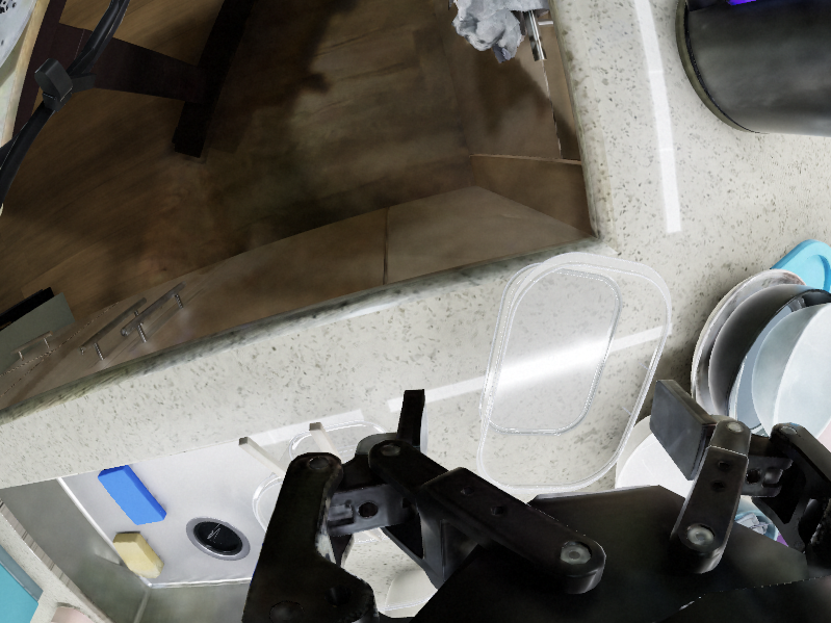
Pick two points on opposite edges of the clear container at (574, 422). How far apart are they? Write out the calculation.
True size ~ 13.0 cm
Edges: (488, 359), (646, 393)
Size in pixels = sqrt((646 - 488)**2 + (393 - 359)**2) = 162 px
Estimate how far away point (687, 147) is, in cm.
30.5
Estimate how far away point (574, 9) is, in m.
0.252
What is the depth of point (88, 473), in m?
0.522
